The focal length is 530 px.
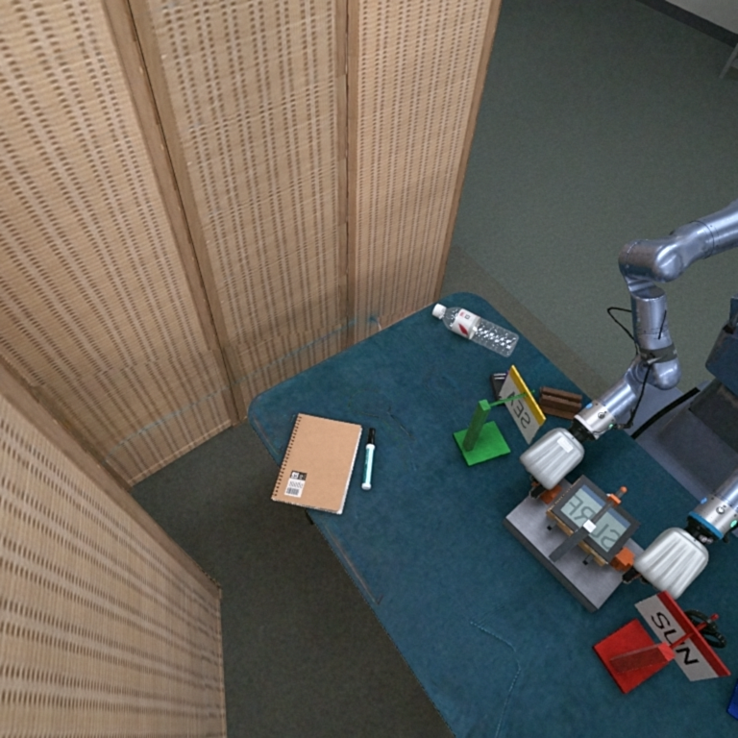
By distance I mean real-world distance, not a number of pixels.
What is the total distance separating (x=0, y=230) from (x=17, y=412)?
55.6 centimetres

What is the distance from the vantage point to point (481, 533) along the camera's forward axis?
3.612 feet

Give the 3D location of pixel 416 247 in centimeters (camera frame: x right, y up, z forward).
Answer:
(17.6, 45.0, 197.9)

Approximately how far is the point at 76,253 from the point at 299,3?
2.296 feet

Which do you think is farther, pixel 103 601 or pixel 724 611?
pixel 724 611

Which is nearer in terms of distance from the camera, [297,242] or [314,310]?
[297,242]

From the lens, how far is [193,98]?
1089mm

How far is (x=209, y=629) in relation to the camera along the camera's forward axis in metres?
1.487

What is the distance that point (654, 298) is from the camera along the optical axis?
93.0cm

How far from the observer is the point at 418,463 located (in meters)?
1.185

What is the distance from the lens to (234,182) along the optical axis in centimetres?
129.0

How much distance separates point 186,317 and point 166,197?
388 millimetres

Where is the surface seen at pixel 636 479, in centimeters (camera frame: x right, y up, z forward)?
(59.1, -24.3, 118.1)

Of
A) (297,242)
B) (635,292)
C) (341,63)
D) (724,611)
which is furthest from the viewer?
(297,242)

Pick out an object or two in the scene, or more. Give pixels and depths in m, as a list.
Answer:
- sea sign [527,422]: 1.098 m
- red white rectangular panel [690,652]: 0.855 m
- brown spiral notebook [307,481]: 1.140 m
- clear plastic water bottle [498,342]: 1.319 m
- red stand [641,656]: 0.863 m
- green stand [474,443]: 1.163 m

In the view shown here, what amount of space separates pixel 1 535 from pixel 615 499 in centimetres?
88.8

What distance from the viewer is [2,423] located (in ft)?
2.041

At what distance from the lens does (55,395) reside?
1384 mm
